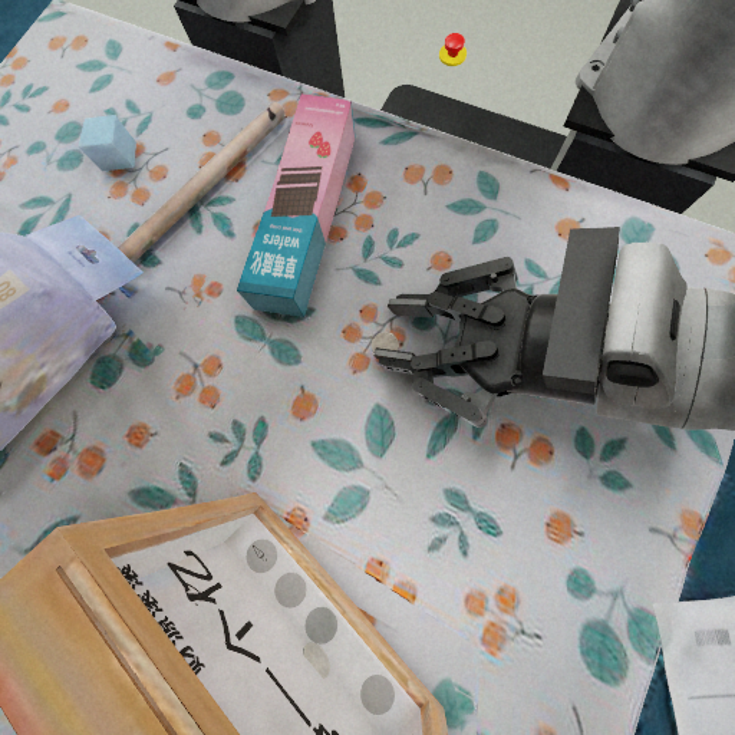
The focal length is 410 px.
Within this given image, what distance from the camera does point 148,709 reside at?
0.435ft

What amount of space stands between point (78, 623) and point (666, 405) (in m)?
0.292

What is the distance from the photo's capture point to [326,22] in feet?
1.859

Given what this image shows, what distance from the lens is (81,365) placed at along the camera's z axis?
1.285 feet

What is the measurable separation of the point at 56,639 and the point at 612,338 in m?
0.258

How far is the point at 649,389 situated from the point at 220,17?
1.957 feet

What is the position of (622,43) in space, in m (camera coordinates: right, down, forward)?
(0.232, -0.295, 0.378)

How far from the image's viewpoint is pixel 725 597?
0.316 meters

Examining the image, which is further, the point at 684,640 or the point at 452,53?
the point at 452,53

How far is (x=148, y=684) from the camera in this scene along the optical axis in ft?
0.441

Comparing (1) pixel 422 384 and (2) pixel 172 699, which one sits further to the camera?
(1) pixel 422 384

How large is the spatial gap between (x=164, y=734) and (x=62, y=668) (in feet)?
0.134

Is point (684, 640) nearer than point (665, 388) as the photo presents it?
No

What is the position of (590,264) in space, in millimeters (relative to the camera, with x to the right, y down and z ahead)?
(123, -57, 229)

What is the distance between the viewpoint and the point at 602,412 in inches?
10.59

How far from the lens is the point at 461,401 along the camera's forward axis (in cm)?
30.7

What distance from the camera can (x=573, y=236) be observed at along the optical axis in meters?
0.239

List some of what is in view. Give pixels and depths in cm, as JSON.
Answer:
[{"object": "light blue cube block", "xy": [121, 148], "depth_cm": 42.7}, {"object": "wooden rolling pin", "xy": [218, 168], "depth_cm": 42.2}]
